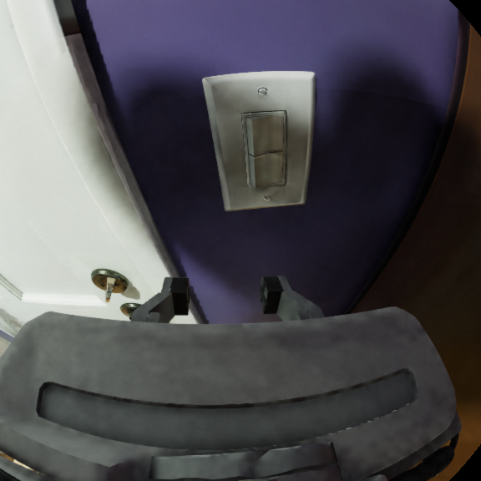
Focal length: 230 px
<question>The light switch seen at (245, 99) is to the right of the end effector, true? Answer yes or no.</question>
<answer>Yes</answer>
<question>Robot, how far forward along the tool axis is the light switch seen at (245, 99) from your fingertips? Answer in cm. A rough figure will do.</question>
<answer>5</answer>
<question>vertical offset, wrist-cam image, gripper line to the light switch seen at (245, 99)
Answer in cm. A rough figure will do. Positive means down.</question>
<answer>-11</answer>
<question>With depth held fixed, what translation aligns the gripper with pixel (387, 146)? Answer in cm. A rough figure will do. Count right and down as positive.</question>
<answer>[15, -10]</answer>
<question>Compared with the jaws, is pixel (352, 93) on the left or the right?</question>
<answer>right</answer>
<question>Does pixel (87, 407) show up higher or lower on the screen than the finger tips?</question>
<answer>Lower</answer>
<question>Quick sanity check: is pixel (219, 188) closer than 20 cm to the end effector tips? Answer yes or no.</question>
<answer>Yes</answer>
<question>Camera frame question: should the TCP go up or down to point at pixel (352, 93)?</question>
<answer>up</answer>
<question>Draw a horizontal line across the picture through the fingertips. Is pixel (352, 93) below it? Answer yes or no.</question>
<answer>No</answer>
